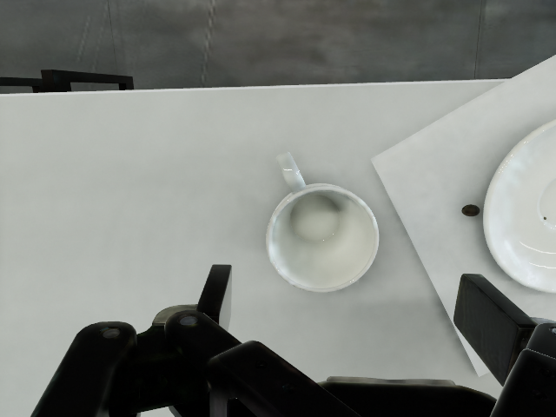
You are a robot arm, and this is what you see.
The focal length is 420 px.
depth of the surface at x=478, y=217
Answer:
approx. 27.9 centimetres
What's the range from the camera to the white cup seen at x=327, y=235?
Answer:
approx. 27.7 centimetres
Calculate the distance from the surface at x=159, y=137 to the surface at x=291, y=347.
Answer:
approx. 17.5 centimetres
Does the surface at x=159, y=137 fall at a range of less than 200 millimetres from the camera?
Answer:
no
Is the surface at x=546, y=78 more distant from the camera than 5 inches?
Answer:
yes
